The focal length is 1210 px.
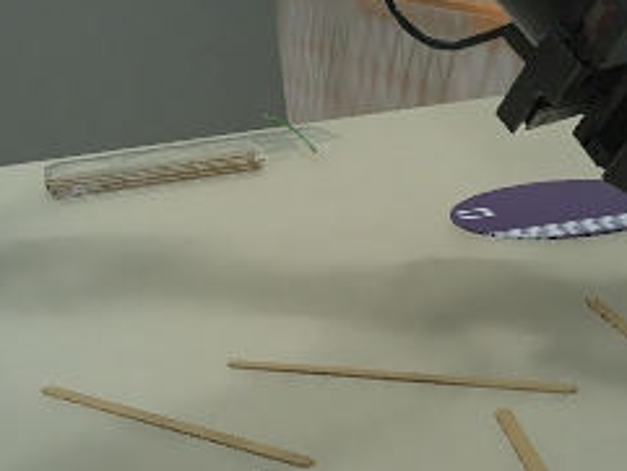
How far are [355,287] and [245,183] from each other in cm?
25.8

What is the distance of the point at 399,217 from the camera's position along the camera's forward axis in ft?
2.205

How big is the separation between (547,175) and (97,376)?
1.141 ft

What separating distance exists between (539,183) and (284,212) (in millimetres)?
149

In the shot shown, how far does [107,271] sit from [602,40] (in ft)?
1.052

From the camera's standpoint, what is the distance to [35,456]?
41.3 centimetres

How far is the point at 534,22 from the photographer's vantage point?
17.23 inches

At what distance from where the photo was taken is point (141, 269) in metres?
0.627

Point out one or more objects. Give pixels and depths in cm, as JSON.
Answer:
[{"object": "purple round sticker", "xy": [584, 204], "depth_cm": 64.7}, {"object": "clear zip bag", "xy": [115, 175], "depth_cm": 81.7}]

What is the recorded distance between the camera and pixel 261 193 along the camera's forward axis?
766mm

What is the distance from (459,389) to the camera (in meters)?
0.429

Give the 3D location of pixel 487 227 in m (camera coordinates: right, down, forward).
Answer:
(0.090, -0.004, 0.622)

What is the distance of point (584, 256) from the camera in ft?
1.854

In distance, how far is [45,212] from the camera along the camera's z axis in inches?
30.79

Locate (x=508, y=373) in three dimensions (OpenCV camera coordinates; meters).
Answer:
(0.071, 0.050, 0.438)
